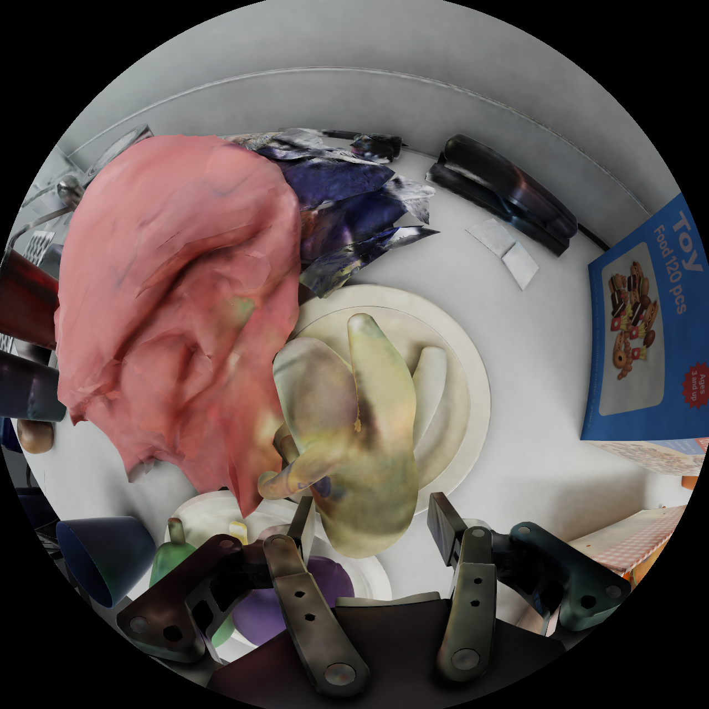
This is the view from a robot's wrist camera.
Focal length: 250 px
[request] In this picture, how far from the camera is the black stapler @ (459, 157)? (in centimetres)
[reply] 17.1 centimetres.
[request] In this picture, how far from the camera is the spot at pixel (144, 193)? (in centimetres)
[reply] 9.5 centimetres.
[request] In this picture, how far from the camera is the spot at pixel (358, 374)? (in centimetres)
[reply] 9.6 centimetres.
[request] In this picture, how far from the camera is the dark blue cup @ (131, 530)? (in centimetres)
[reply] 11.5 centimetres.
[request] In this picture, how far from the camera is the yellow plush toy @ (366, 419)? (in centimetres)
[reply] 9.5 centimetres.
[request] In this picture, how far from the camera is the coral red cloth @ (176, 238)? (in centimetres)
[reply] 8.7 centimetres.
